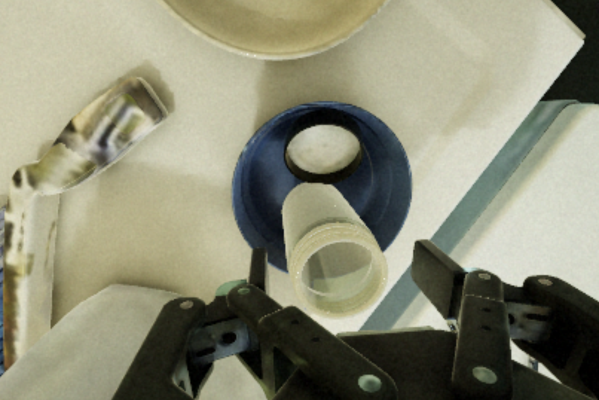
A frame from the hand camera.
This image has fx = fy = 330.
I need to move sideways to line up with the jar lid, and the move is 1.0 centimetres right.
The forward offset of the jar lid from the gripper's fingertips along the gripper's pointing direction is 6.2 centimetres.
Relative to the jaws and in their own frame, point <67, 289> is 19.5 centimetres left, 6.3 centimetres down and 8.5 centimetres forward.
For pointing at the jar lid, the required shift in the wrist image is up.
